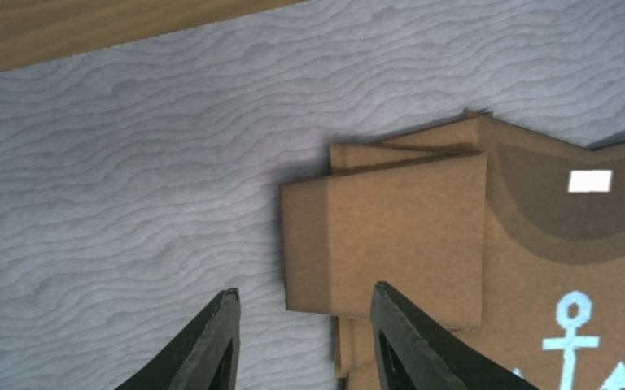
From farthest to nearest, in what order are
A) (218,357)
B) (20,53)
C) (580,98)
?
(20,53) → (580,98) → (218,357)

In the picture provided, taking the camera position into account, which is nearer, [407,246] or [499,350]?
[407,246]

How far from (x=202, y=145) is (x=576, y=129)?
0.650 ft

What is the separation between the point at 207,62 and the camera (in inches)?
5.38

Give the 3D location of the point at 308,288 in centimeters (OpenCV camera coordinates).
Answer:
(-0.2, 4.6, 14.3)

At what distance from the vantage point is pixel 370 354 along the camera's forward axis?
0.154 metres

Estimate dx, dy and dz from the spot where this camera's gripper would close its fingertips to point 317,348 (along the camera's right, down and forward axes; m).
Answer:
(0.005, 0.053, 0.071)

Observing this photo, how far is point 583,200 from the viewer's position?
160mm

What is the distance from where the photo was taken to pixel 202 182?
0.475ft

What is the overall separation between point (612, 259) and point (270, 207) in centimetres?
19.3

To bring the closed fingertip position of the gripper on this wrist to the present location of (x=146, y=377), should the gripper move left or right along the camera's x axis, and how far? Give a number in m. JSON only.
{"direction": "left", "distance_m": 0.027}

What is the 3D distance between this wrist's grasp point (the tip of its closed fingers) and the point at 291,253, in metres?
0.049

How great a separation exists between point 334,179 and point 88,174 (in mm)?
118

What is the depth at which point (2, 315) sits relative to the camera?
5.74 inches

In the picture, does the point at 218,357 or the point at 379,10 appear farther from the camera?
the point at 379,10

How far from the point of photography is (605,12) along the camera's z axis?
5.91 inches

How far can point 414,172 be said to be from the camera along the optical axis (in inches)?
5.51

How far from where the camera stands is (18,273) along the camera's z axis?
0.143 meters

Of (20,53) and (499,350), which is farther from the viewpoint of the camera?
(20,53)

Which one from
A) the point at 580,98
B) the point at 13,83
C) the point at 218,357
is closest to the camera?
the point at 218,357

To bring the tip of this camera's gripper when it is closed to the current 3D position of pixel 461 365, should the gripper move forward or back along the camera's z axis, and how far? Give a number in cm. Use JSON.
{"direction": "back", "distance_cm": 4.2}

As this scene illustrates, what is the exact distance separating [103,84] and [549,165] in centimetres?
22.6

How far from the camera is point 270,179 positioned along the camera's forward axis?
0.148 m

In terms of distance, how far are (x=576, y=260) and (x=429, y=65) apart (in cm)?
13.8

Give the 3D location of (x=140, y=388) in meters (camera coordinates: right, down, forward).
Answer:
(-0.029, 0.032, 0.049)

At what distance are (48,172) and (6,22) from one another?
5.82 inches

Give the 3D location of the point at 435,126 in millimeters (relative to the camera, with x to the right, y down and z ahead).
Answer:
(62, -35, 147)
